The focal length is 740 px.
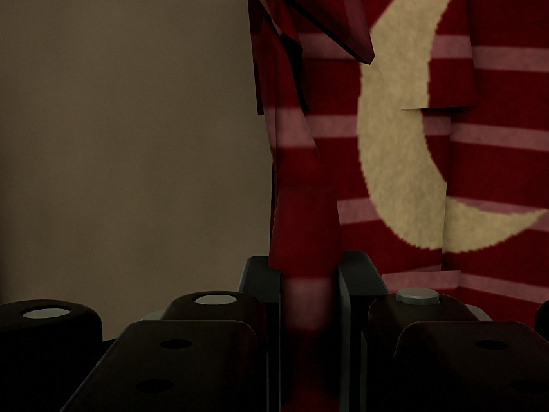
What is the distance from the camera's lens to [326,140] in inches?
8.54

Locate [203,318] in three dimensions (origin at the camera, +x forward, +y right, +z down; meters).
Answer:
(0.079, -0.008, 0.012)

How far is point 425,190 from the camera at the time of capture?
9.87 inches

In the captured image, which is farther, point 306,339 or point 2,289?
point 2,289

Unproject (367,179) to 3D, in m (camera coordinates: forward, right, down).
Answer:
(0.231, 0.029, -0.008)

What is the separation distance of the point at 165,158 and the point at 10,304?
23.5cm

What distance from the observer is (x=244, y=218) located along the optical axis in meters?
0.304

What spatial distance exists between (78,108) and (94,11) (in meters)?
0.043

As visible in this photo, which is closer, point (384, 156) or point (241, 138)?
point (384, 156)

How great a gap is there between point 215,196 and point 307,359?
199mm

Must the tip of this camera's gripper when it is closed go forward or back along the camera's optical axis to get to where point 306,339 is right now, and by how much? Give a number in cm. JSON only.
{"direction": "back", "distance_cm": 2.0}

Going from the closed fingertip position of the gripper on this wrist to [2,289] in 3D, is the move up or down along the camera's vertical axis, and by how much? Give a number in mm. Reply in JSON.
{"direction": "down", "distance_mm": 23}

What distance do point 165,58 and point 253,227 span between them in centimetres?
7.9

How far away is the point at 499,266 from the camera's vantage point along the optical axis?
254mm

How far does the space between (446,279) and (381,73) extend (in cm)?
7.7

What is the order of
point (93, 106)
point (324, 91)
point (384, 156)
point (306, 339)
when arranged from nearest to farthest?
point (306, 339), point (324, 91), point (384, 156), point (93, 106)

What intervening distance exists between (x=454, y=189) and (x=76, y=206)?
176 mm

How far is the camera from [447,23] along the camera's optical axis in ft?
0.794

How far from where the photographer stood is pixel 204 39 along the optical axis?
30.1cm

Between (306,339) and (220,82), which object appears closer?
(306,339)

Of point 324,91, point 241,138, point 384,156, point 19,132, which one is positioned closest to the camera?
point 324,91

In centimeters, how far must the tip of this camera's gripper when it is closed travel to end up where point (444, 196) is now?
13.8

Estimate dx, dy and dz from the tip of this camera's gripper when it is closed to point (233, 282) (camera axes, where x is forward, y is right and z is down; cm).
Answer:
(17.8, -2.3, 1.3)

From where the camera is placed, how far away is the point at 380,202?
0.777 feet

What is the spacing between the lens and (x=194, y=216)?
0.315 m

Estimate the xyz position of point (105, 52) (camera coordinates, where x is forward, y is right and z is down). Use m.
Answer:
(0.324, -0.073, -0.067)

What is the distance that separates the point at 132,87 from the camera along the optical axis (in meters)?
0.320
